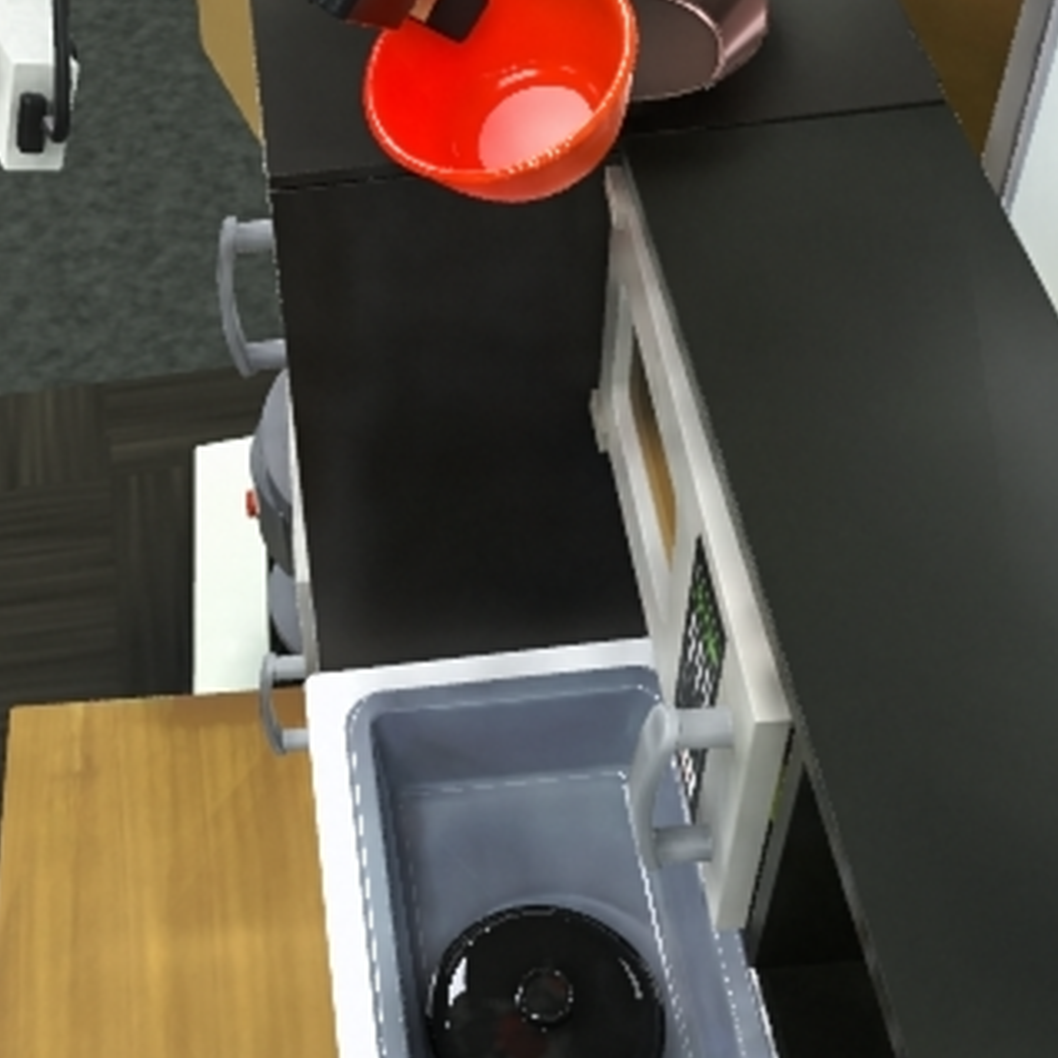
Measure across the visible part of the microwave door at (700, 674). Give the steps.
True size ≈ 23.5 cm
Edge pixels: (664, 303), (726, 927)
Size in pixels = √((726 − 664)² + (927 − 303)²) = 627 px
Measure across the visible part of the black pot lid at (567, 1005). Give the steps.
True size ≈ 12.3 cm
Edge pixels: (426, 1018), (661, 997)
Size in pixels = √((661 − 426)² + (1018 − 997)²) = 236 px
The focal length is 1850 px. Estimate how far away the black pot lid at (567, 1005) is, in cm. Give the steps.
Distance from the camera = focal length × true size / size in pixels = 1850 × 12.3 / 236 = 96.4 cm
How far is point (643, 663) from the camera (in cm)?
103.0
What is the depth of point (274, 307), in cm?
249.0
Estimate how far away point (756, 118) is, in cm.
76.9
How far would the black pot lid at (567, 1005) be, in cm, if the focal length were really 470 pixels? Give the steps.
Distance from the camera = focal length × true size / size in pixels = 470 × 12.3 / 236 = 24.5 cm
